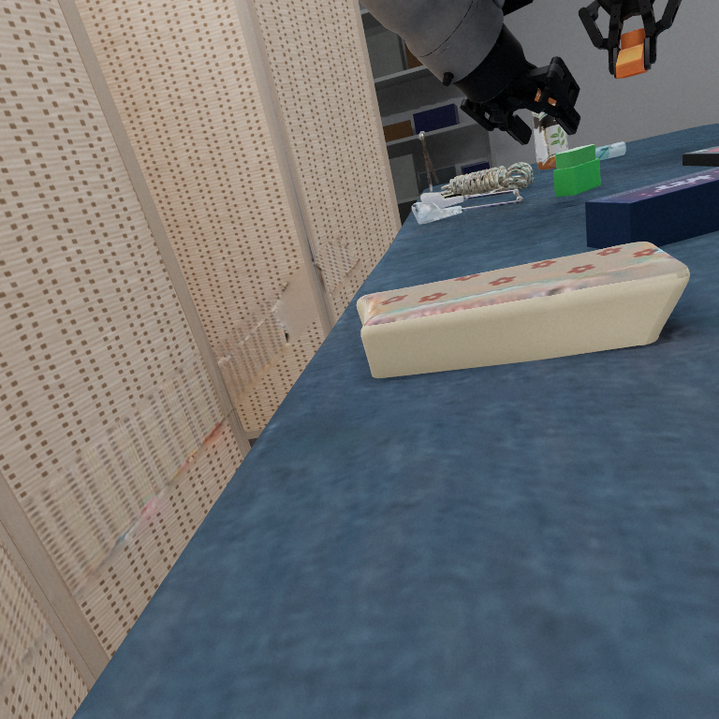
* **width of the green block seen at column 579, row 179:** 69 millimeters.
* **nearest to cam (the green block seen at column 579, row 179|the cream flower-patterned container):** The cream flower-patterned container.
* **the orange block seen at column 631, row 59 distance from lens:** 683 millimeters.
